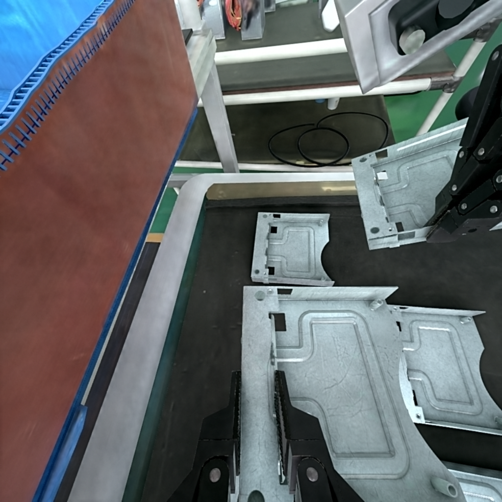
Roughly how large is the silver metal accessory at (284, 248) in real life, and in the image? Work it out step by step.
True size ~ 10.8 cm
Edges: (254, 248), (322, 250)
Size in pixels = sqrt((322 - 254)**2 + (250 - 248)**2) = 68 px
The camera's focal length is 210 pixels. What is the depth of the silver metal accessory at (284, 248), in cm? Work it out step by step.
Depth = focal length * true size / size in pixels = 210 * 10.8 / 68 = 33.4 cm
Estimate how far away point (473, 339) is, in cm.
24.3
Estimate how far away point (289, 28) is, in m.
0.894
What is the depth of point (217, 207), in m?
0.395
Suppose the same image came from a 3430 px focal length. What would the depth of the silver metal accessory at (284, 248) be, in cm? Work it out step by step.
Depth = focal length * true size / size in pixels = 3430 * 10.8 / 68 = 544.8 cm
